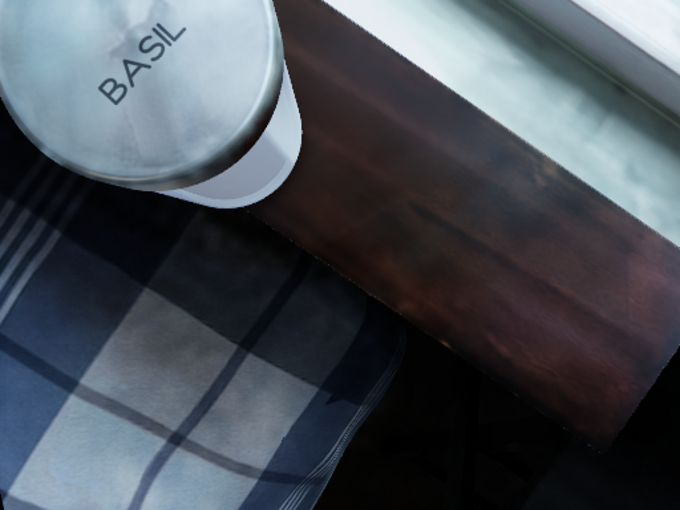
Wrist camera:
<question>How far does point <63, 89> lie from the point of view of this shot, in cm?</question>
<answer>In camera coordinates, point <63, 89> has a depth of 9.6 cm.</answer>
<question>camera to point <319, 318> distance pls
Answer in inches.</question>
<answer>The camera is separated from point <319, 318> by 18.1 in.</answer>
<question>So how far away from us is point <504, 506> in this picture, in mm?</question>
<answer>The camera sees point <504, 506> at a depth of 1130 mm.</answer>
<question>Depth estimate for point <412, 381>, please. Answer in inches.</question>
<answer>Point <412, 381> has a depth from the camera of 44.2 in.</answer>
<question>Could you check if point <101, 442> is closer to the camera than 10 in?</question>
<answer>Nope</answer>
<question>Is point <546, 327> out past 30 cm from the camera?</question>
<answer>Nope</answer>
